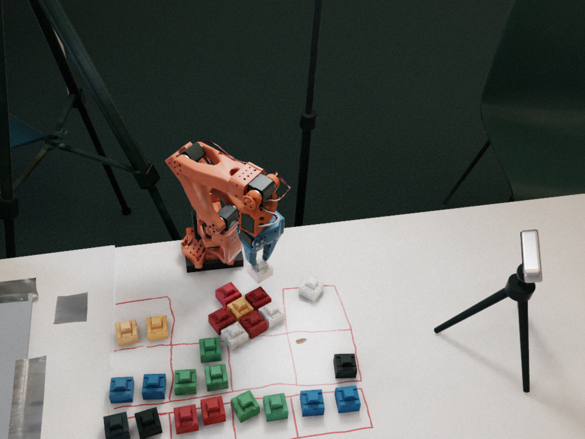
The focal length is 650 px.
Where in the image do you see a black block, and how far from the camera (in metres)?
(144, 421), 0.911 metres

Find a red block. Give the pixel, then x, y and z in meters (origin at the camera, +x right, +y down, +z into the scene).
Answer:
(217, 415), at (-0.107, 0.280, 0.933)

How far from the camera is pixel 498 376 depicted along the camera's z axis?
1.028 metres

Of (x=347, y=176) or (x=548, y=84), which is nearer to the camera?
(x=548, y=84)

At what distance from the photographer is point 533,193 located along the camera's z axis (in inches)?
69.56

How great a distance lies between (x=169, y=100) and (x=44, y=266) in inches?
67.94

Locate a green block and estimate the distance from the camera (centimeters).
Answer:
(188, 386), 96.2 centimeters

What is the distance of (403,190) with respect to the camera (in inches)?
96.08

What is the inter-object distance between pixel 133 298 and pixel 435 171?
1680 mm

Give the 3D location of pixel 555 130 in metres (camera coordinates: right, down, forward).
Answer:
(0.809, -0.273, 2.007)

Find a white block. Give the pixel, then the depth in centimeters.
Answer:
(257, 272), 107.0 centimeters

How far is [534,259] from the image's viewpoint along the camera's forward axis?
2.948 feet

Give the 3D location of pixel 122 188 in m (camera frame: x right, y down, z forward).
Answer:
(-0.615, -0.111, 2.361)

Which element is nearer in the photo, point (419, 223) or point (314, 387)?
point (314, 387)

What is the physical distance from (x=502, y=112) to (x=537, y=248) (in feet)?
3.913

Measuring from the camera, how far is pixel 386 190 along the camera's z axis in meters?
2.433

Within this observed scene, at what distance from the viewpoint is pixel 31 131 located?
1.835m

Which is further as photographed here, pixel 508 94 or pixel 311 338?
pixel 508 94

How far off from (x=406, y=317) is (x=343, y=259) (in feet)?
0.526

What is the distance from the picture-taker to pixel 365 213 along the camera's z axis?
2342mm

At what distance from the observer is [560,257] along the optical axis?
1216mm
